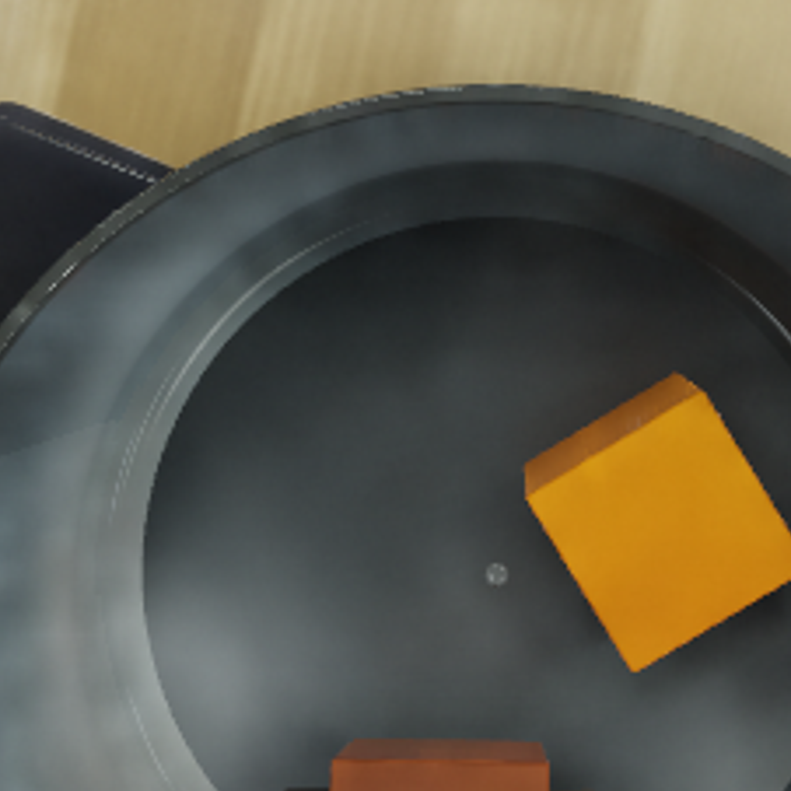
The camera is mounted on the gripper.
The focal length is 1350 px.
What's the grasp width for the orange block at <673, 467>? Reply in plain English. The width across the orange block at <673, 467> works out to 2.5 cm.
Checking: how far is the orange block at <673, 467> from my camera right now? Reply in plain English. Looking through the camera, the orange block at <673, 467> is about 16.4 cm away.
